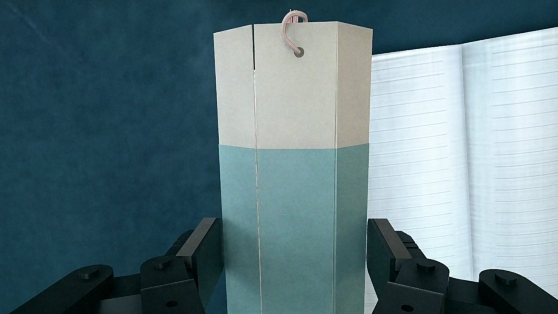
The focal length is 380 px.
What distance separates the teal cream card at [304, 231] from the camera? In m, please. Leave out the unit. 0.135
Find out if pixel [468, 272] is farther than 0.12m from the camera yes
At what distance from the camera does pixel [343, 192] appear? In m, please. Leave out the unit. 0.135
